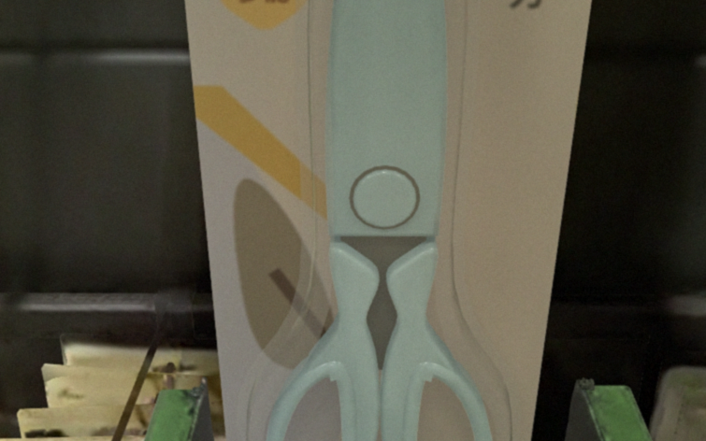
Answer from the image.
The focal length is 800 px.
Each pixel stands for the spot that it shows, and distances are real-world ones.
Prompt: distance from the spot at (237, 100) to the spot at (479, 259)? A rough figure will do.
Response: Estimated: 8 centimetres.

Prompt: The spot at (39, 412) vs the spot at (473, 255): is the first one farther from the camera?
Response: yep

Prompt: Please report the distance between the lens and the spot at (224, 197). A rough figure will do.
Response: Looks like 21 centimetres.

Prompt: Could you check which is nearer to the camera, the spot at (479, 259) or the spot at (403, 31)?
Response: That's the spot at (403, 31).

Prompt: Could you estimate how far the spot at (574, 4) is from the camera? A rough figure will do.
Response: 19 centimetres, roughly.

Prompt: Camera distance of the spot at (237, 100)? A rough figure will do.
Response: About 20 centimetres from the camera.

